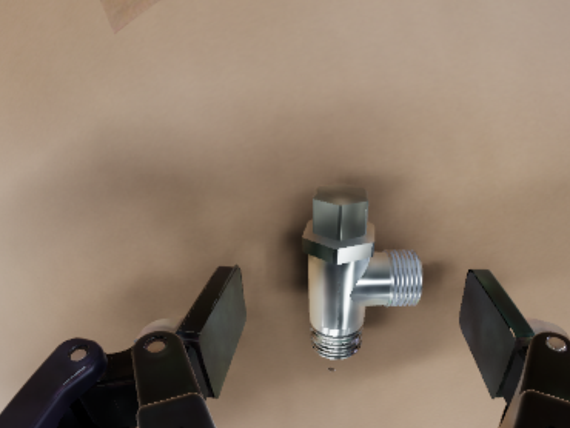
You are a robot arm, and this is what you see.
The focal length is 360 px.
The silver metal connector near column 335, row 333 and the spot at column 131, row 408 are 3 in apart.
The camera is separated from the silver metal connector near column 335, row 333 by 4 in.
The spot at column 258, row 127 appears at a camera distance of 4 in.
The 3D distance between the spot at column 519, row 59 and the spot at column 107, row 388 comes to 6 in.
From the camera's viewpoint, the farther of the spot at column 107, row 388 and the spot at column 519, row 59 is the spot at column 519, row 59.
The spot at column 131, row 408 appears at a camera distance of 3 in.
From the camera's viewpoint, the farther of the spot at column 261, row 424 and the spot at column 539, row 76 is the spot at column 261, row 424.
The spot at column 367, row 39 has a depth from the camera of 4 in.
